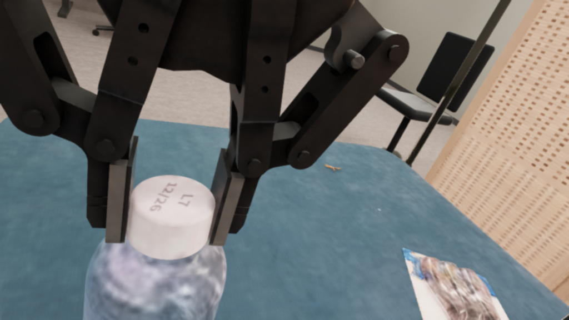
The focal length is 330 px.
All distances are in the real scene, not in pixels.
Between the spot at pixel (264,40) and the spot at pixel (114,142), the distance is 5.6 cm.
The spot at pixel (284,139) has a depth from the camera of 12.2 cm.
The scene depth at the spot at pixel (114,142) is 10.1 cm.
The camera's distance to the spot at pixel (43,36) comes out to 9.8 cm.
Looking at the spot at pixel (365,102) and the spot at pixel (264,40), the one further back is the spot at pixel (365,102).
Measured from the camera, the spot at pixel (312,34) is 10.1 cm away.
